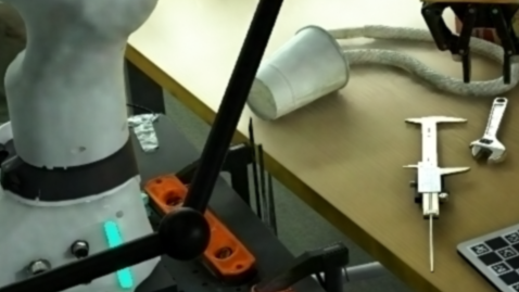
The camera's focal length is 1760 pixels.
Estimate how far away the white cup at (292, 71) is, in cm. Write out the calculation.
Actual size ≈ 7.6 cm
Edge pixels: (281, 46), (307, 104)
Size in the image = sqrt((307 - 281)^2 + (104 - 46)^2) = 64 px
Distance = focal length * actual size / size in the image = 1760 * 7.6 / 64 = 209.0 cm
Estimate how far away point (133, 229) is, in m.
1.684
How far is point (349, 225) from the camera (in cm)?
190.3
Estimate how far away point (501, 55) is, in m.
2.153
